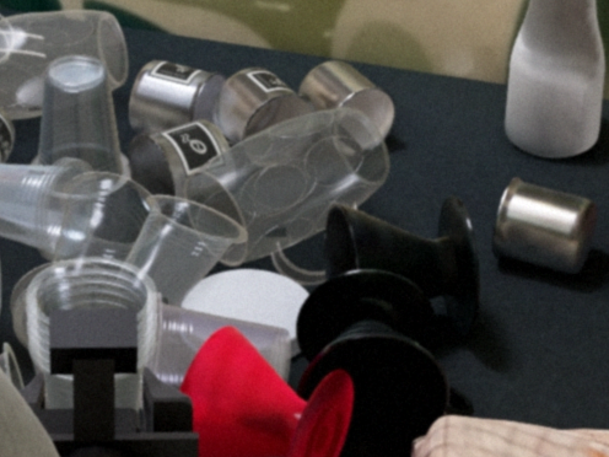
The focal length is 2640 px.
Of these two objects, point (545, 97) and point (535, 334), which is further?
point (545, 97)

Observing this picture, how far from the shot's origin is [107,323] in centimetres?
126.6

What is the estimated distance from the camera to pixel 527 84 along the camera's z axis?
70.91 inches

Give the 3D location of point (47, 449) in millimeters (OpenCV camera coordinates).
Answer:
(-98, 84, 1005)

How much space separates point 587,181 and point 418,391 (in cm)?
30.0

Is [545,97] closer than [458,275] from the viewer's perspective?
No

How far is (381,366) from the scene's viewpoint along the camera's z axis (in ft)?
5.217

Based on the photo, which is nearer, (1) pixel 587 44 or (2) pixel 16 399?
(2) pixel 16 399

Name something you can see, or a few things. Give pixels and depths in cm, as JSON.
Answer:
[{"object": "red coffee dripper", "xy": [252, 428], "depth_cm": 150.1}, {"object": "black coffee dripper", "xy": [438, 268], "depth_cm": 162.9}, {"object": "white bottle", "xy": [558, 108], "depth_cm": 180.2}]

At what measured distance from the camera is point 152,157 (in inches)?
69.95

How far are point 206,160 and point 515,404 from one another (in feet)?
0.912

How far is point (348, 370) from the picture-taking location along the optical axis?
1.586m

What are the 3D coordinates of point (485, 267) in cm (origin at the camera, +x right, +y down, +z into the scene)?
(11.8, 2.5, 172.2)

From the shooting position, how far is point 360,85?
1.810m

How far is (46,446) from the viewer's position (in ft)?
3.295

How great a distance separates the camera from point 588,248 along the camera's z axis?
172.3 centimetres

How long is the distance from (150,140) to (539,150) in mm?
272

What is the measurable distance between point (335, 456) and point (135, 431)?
0.257 meters
